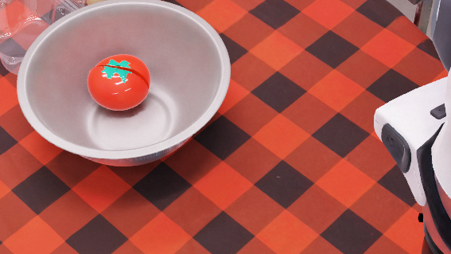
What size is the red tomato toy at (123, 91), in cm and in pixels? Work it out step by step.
Real span ≈ 5.8 cm
Edge pixels: (87, 81), (145, 97)
Apparent span = sqrt((145 - 87)^2 + (97 - 81)^2) = 60 px
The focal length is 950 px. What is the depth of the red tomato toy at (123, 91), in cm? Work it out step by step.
Depth = focal length * real span / apparent span = 950 * 5.8 / 60 = 91.8 cm
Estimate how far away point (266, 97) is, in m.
0.947
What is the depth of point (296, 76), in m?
0.962
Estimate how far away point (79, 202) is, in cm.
87.8
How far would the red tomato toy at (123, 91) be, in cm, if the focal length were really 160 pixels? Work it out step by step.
Depth = focal length * real span / apparent span = 160 * 5.8 / 60 = 15.5 cm
